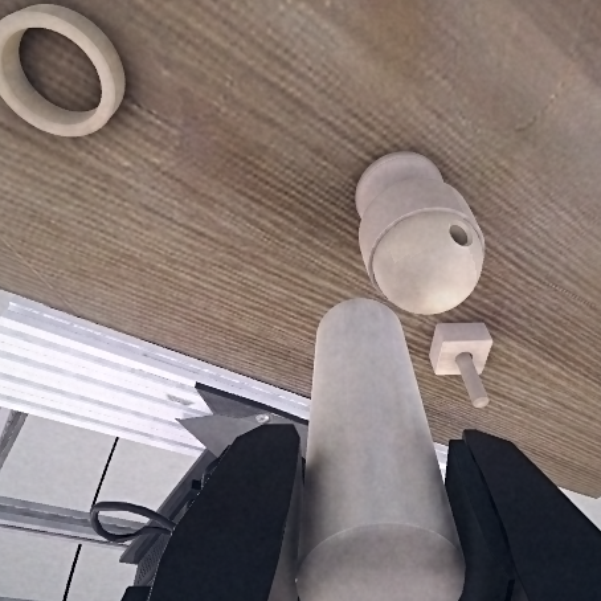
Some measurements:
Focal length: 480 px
Question: Would you say the wooden egg cup at x=405, y=185 or the wooden cube at x=444, y=360 is farther from the camera?
Answer: The wooden cube

Question: How wide does the hand have to open to take the wooden ball at x=432, y=264?
Answer: Approximately 0.040 m

Question: Not the pixel distance, the real one: how far is the thin wooden cylinder at x=477, y=399 from the wooden ball at x=432, y=264?
Answer: Approximately 0.117 m

Question: The thin wooden cylinder at x=477, y=399 and the wooden ball at x=432, y=264: which one is nearer to the camera?
Answer: The wooden ball

